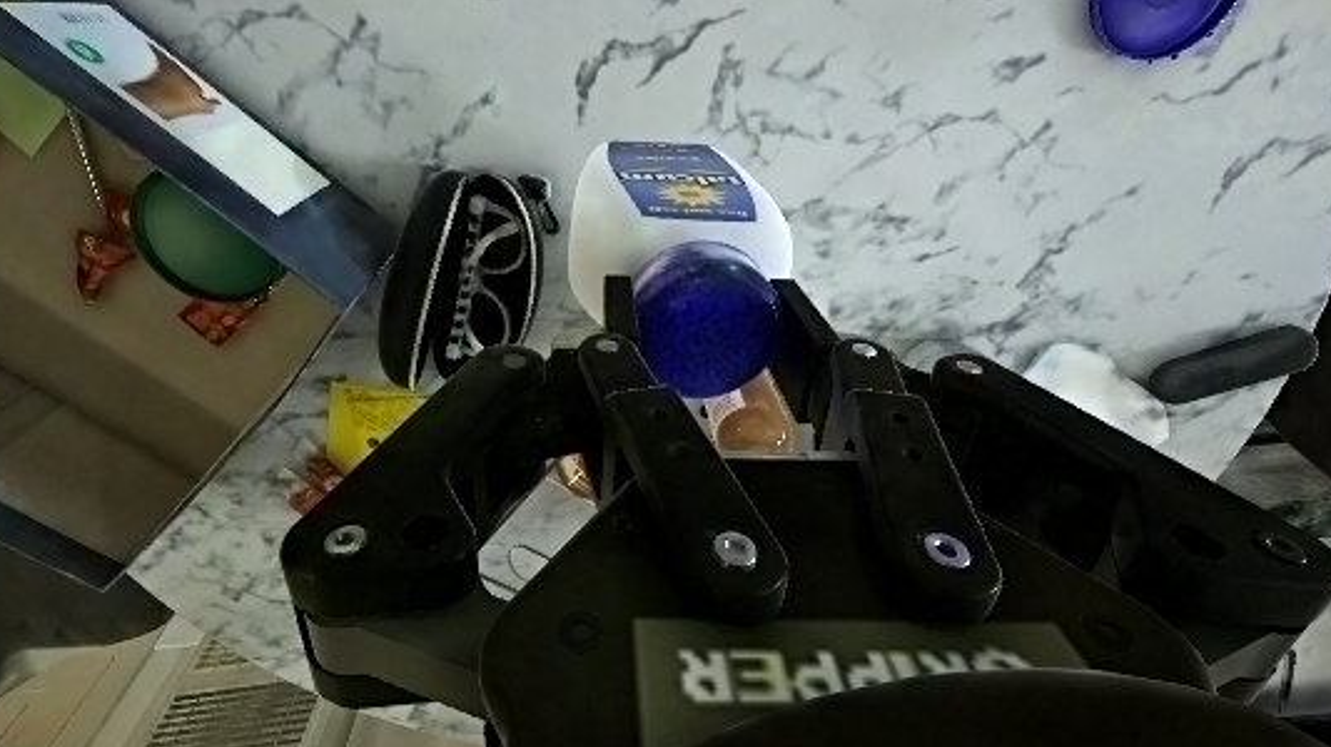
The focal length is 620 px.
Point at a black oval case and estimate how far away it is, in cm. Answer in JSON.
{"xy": [412, 270], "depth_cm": 36.4}
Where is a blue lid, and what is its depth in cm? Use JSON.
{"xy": [1150, 1], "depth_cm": 37.5}
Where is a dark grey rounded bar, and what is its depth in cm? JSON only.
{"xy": [1252, 357], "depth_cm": 46.9}
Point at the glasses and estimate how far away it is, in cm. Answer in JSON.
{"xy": [477, 327], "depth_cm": 45.6}
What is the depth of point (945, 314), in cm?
47.3
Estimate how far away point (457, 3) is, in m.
0.38
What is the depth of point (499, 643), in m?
0.07
